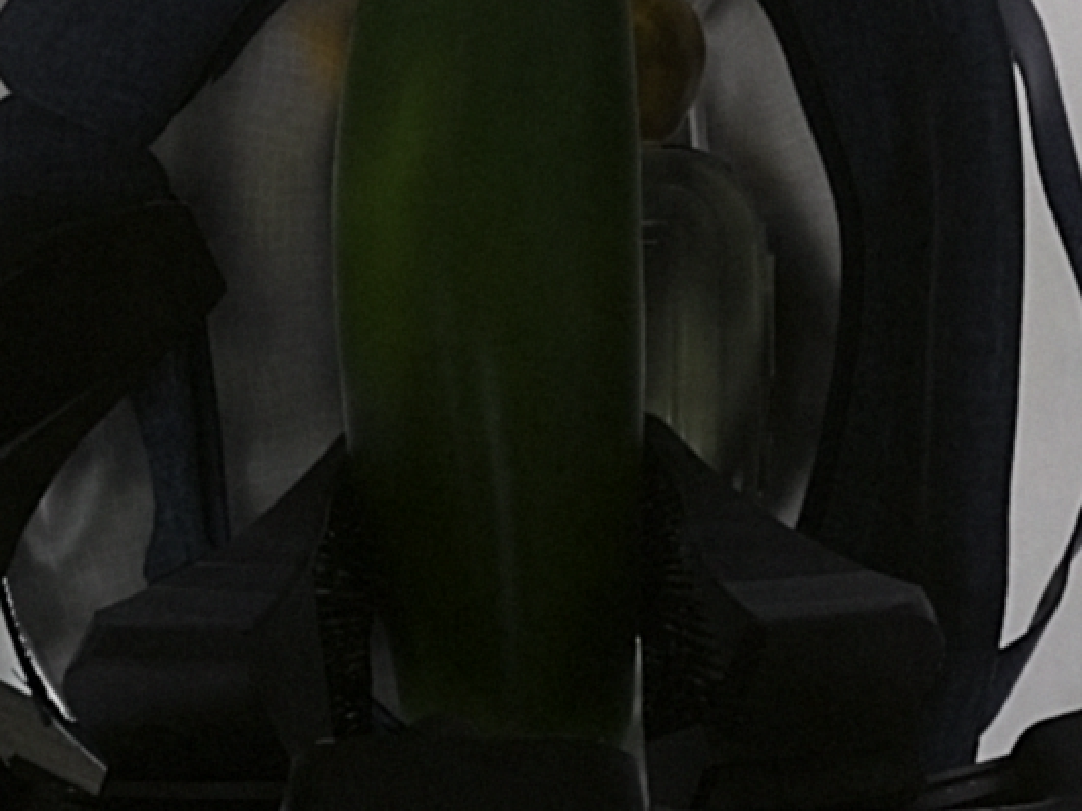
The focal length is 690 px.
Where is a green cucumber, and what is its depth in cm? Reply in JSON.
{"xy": [515, 479], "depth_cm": 8.2}
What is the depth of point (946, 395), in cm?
8.2
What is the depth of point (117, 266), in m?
0.10
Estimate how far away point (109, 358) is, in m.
0.10
